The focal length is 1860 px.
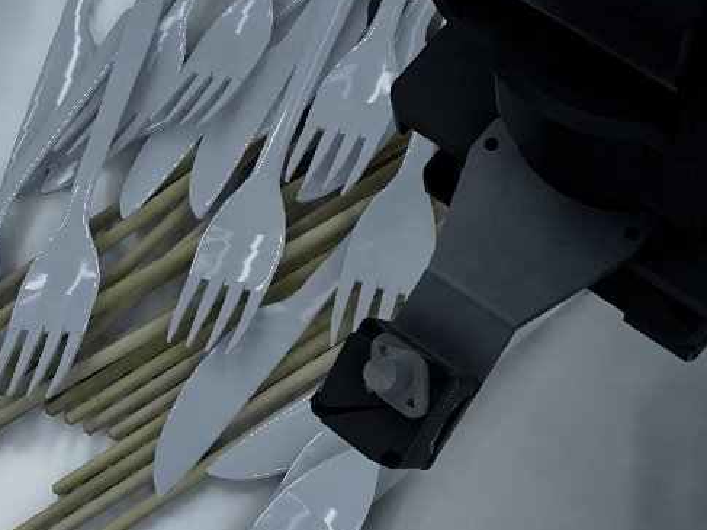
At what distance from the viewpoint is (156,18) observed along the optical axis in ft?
2.13

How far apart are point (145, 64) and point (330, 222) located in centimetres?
9.6

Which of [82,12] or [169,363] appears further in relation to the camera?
[82,12]

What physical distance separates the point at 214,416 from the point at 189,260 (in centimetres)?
5.7

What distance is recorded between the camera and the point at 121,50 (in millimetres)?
643

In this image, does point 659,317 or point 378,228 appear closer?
point 659,317

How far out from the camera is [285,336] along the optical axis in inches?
23.10

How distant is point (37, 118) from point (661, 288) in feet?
0.95

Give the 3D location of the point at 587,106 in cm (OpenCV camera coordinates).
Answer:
(4.8, -3.3, 38.4)

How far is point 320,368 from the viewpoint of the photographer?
0.58 m

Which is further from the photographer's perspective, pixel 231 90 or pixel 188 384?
pixel 231 90

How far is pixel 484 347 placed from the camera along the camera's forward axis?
0.42m

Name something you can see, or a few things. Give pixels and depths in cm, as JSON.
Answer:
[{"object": "white fork", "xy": [318, 513], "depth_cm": 55.8}, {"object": "white knife", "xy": [214, 405], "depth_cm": 58.0}]

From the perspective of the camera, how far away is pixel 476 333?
418 mm

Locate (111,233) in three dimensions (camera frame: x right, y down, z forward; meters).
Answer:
(-0.079, -0.010, 0.610)

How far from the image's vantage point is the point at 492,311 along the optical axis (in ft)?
1.37

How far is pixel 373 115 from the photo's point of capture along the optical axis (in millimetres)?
612

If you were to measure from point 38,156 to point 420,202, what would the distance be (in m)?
0.13
